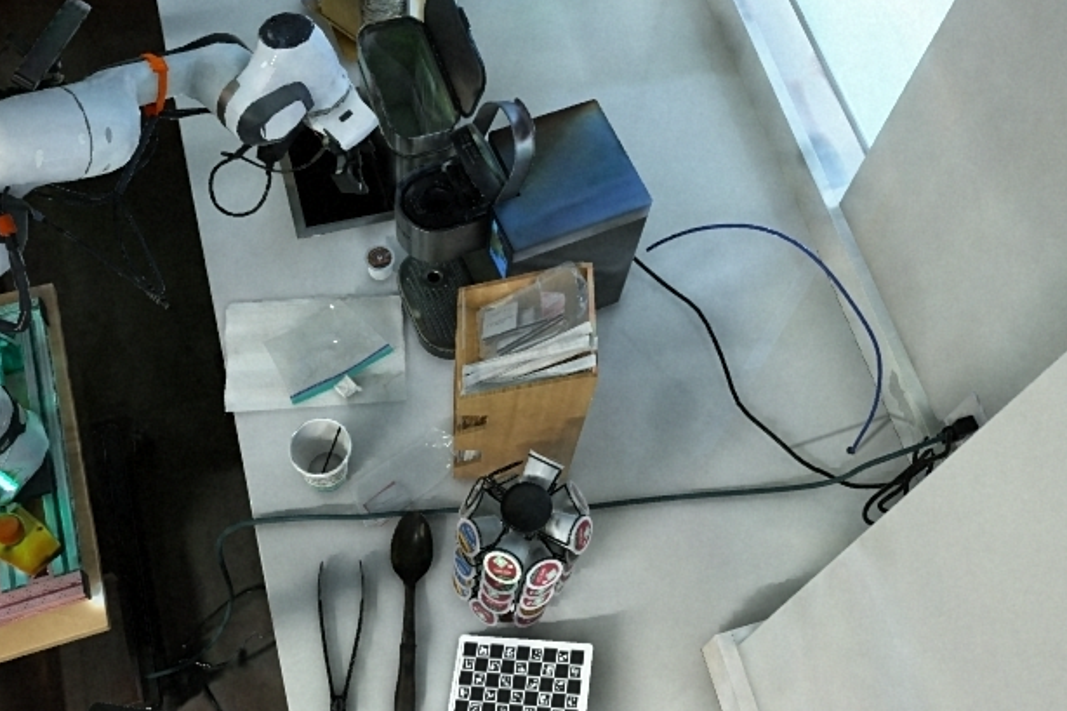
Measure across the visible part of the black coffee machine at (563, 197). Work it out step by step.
True size ~ 34.6 cm
Edges: (420, 166), (647, 216)
Size in the image = sqrt((647 - 420)**2 + (216 - 166)**2) = 232 px
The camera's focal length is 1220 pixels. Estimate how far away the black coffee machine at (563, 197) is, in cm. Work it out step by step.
Depth = focal length * true size / size in the image = 1220 * 34.6 / 232 = 181.9 cm
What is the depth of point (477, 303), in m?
1.719
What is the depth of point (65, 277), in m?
2.927
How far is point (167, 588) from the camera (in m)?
2.602
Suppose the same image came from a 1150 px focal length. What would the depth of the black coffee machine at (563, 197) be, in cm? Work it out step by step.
Depth = focal length * true size / size in the image = 1150 * 34.6 / 232 = 171.5 cm
